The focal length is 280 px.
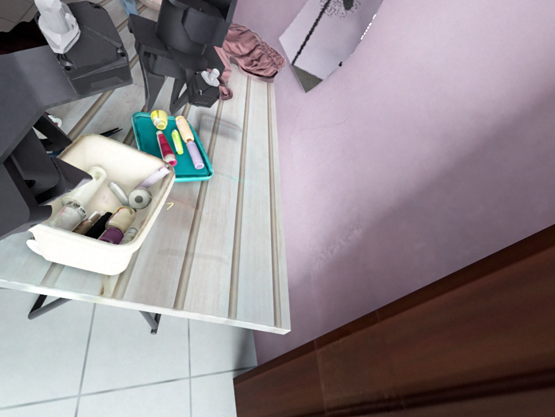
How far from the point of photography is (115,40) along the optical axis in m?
0.106

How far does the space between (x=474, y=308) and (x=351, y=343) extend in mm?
246

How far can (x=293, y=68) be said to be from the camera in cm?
114.1

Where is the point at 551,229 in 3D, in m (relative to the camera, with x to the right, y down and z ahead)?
(0.325, 0.024, 0.345)

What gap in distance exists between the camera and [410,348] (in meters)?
0.468

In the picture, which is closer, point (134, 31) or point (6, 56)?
point (6, 56)

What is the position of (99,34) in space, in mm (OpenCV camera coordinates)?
(-72, -70, 104)

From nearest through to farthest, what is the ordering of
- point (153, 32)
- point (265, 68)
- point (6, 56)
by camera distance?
point (6, 56)
point (153, 32)
point (265, 68)

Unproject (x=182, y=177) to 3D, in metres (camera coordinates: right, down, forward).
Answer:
(-0.130, -0.042, 0.365)

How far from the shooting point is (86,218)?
0.269 m

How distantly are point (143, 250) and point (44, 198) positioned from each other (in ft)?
0.503

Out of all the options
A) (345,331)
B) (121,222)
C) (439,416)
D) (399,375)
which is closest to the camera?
(121,222)

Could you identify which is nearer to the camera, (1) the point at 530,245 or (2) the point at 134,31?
(2) the point at 134,31

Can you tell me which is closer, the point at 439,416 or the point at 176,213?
the point at 176,213

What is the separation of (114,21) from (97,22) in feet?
1.914

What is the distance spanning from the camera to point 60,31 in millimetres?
95

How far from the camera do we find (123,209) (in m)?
0.281

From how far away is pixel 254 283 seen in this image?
1.113 feet

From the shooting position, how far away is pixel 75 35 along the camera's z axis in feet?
0.324

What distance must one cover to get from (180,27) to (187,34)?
11mm

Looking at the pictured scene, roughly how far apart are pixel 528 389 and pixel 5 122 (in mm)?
534

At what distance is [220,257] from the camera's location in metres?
0.335

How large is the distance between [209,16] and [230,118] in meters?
0.258
